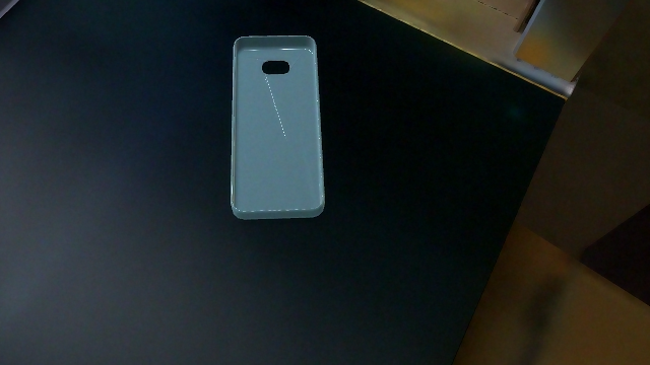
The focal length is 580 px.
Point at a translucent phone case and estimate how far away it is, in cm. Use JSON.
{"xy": [285, 180], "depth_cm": 38.3}
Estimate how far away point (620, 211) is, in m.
1.224
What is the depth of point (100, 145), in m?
0.389
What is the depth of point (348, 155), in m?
0.394
